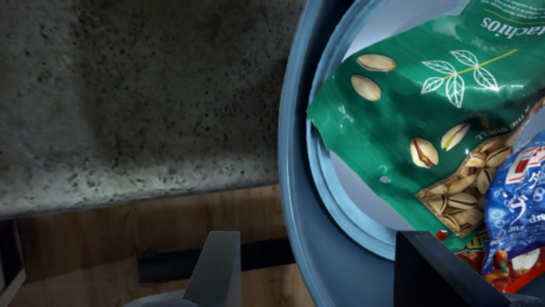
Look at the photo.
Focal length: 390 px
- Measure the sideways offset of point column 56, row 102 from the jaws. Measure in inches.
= left: 5.7
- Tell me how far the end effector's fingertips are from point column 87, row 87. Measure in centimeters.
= 20.6
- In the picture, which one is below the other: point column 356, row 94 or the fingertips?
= the fingertips
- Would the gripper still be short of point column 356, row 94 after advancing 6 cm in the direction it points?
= yep
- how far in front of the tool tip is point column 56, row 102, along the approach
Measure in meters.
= 0.149
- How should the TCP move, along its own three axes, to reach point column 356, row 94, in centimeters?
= right: 4.0; up: 4.5; forward: 14.6
